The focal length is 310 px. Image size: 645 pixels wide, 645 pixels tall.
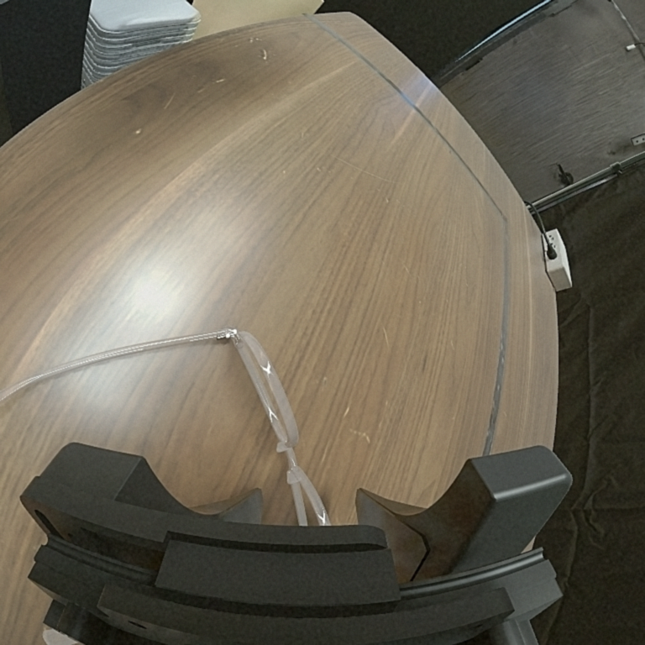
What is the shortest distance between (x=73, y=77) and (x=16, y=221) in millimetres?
425

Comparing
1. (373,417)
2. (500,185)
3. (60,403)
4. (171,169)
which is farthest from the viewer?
(500,185)

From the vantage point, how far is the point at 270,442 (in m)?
0.159

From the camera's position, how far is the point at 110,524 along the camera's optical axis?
1.17 inches

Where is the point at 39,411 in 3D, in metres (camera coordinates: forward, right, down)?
(0.097, -0.127, 0.040)

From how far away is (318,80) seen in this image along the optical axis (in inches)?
10.30

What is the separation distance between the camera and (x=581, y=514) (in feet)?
0.995

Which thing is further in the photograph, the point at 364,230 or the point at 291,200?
the point at 364,230

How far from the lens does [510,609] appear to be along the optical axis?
20 mm

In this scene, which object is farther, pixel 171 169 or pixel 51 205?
pixel 171 169

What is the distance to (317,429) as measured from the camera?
0.177 m

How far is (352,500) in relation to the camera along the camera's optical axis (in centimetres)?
17.8

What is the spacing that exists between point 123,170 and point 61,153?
0.044 meters

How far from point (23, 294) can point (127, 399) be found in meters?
0.075

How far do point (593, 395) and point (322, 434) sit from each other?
0.528m

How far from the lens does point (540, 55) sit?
891 millimetres

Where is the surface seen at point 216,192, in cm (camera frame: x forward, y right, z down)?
(17.2, -6.4, -7.9)
